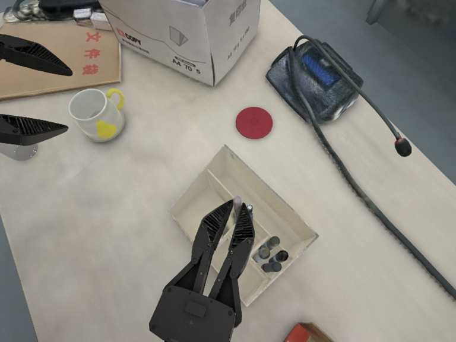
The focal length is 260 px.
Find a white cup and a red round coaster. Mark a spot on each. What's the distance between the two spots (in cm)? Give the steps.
White cup: at (104, 116), depth ≈ 55.4 cm
Red round coaster: at (252, 129), depth ≈ 62.0 cm
Difference in the image plane ≈ 32.7 cm
Depth difference = 62.0 − 55.4 = 6.6 cm
Total distance = √(difference in the image plane² + depth difference²) = √(32.7² + 6.6²) = 33.4 cm
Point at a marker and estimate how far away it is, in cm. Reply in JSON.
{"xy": [260, 256], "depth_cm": 37.2}
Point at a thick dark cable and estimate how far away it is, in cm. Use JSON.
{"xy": [344, 171], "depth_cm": 56.7}
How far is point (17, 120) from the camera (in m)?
0.310
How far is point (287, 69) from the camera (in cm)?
64.6
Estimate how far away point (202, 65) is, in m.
0.610
